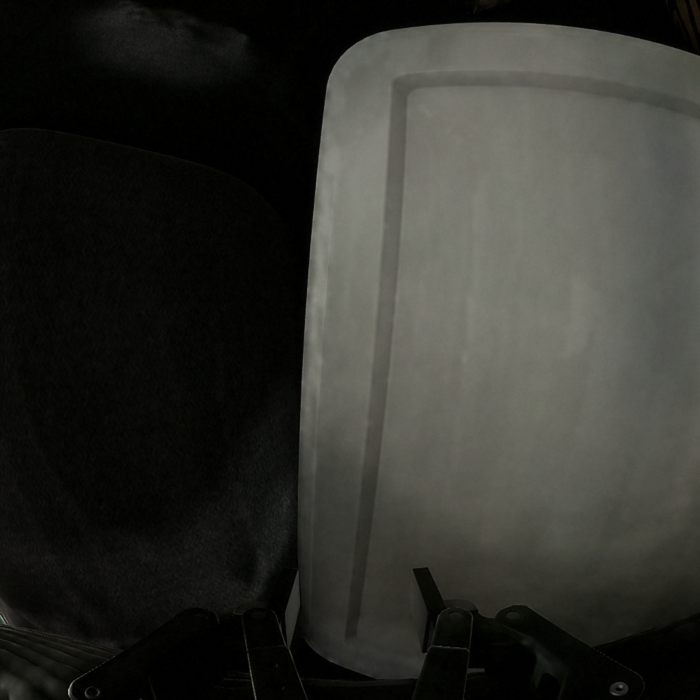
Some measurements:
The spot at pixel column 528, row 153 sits 176 millimeters from the camera.
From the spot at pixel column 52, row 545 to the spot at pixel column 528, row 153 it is 381 millimeters.
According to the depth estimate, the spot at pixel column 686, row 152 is 127 millimeters from the camera.
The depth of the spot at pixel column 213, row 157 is 268 millimeters.
